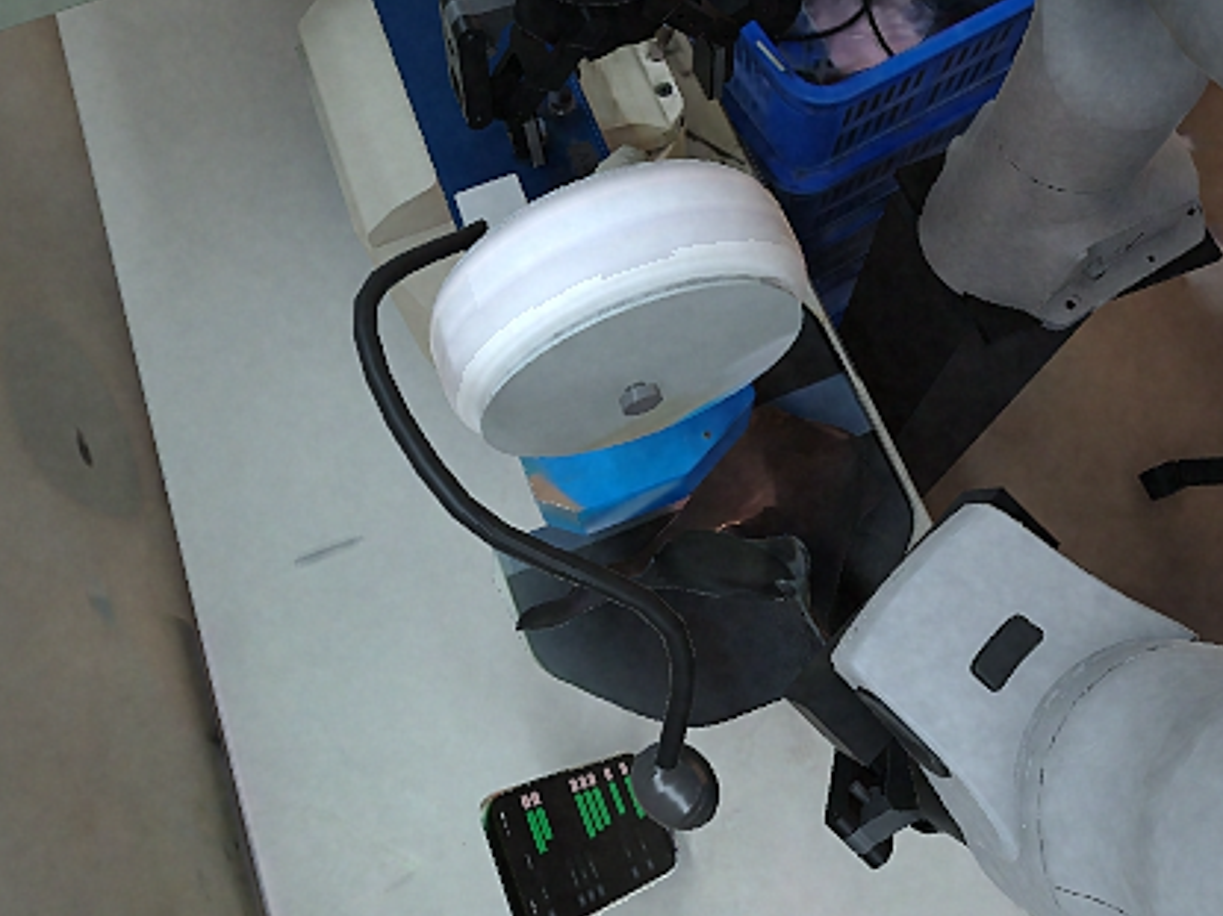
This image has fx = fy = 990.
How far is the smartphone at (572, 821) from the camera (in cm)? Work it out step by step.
Real span ≈ 8.2 cm
Endpoints: (556, 771), (602, 912)
Apparent span = √((602 - 556)² + (912 - 771)²) = 148 px
Distance = focal length · real span / apparent span = 990 · 8.2 / 148 = 54.9 cm
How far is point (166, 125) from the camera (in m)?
0.900
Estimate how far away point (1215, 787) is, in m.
0.193
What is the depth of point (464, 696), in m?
0.724
